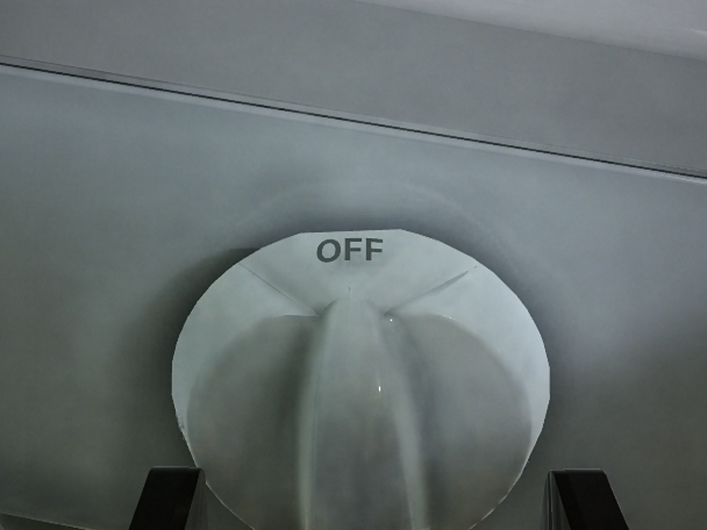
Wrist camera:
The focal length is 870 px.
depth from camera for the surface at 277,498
around 13.9 centimeters
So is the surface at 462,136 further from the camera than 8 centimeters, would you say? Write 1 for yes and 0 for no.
1
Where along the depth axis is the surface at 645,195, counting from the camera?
around 13.8 centimeters
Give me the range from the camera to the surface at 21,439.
around 16.2 centimeters
